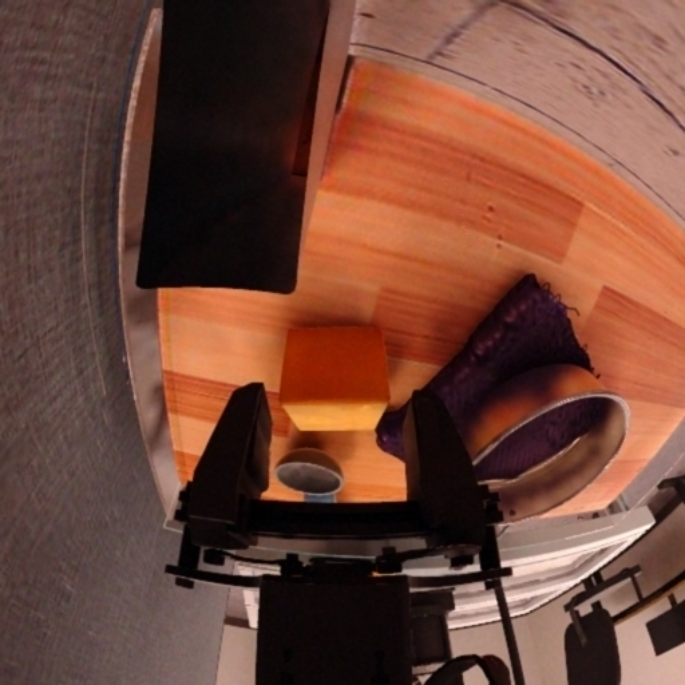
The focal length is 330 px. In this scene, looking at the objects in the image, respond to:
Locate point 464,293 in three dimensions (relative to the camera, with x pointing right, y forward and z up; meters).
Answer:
(0.050, 0.128, 0.020)

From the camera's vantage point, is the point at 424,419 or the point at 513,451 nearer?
the point at 424,419

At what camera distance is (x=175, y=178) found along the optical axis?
0.016m

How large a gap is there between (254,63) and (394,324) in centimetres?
11.7

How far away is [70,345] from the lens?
0.143 m

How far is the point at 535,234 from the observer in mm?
115

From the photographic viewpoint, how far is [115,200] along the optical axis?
0.157 m

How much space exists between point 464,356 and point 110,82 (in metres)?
0.226

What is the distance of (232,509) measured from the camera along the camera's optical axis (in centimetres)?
7.8

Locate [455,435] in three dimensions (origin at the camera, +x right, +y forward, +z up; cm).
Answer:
(3.6, 9.8, -2.9)

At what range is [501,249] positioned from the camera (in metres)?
0.118

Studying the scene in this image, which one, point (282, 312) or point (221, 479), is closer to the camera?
point (221, 479)

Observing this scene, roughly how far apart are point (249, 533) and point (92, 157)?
0.617 feet

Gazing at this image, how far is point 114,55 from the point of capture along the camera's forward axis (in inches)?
3.83

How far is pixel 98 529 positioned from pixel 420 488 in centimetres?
24.1

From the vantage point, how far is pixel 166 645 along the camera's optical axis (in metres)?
0.287
